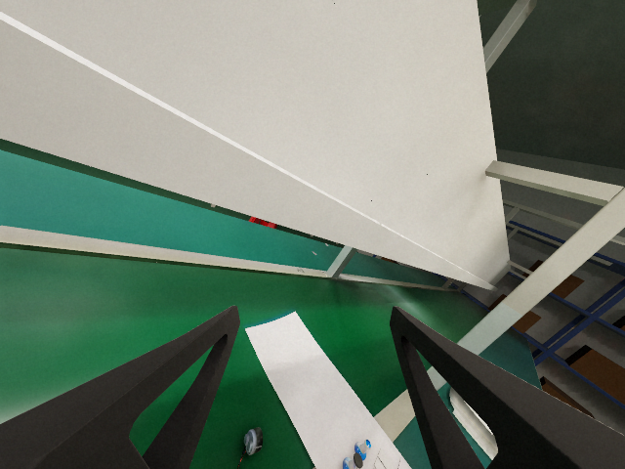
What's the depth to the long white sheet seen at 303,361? 37.9 cm
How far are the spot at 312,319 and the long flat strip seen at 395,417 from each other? 25.2 cm
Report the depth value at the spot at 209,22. 13.6 cm
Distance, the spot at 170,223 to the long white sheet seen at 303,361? 51.4 cm
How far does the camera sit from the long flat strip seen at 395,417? 37.6 cm
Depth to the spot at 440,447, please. 6.7 cm
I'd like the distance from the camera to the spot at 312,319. 50.6 cm
